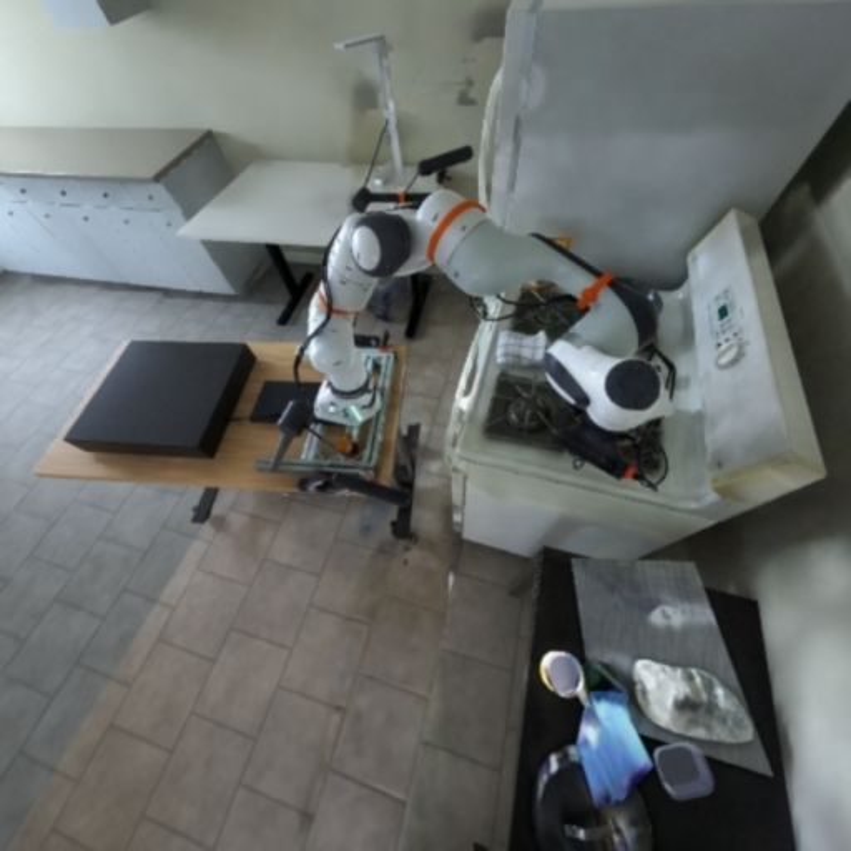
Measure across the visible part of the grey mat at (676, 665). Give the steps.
True size ≈ 25.2 cm
Edge pixels: (625, 684), (726, 647)
Size in the image = √((726 − 625)² + (684 − 647)²) = 108 px
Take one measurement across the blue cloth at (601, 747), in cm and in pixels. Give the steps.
True size ≈ 12.7 cm
Edge pixels: (580, 754), (638, 737)
Size in the image = √((638 − 580)² + (754 − 737)²) = 60 px
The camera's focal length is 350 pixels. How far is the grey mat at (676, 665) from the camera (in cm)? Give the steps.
Distance from the camera = focal length × true size ÷ size in the image = 350 × 25.2 ÷ 108 = 81.7 cm
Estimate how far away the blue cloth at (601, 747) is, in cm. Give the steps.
Distance from the camera = focal length × true size ÷ size in the image = 350 × 12.7 ÷ 60 = 74.1 cm
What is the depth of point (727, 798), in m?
0.690
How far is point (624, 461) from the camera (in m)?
0.609
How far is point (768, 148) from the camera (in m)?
0.844
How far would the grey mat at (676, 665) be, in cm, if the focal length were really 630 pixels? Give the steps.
Distance from the camera = focal length × true size ÷ size in the image = 630 × 25.2 ÷ 108 = 147.0 cm
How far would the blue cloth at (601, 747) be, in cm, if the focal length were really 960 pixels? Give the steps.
Distance from the camera = focal length × true size ÷ size in the image = 960 × 12.7 ÷ 60 = 203.2 cm
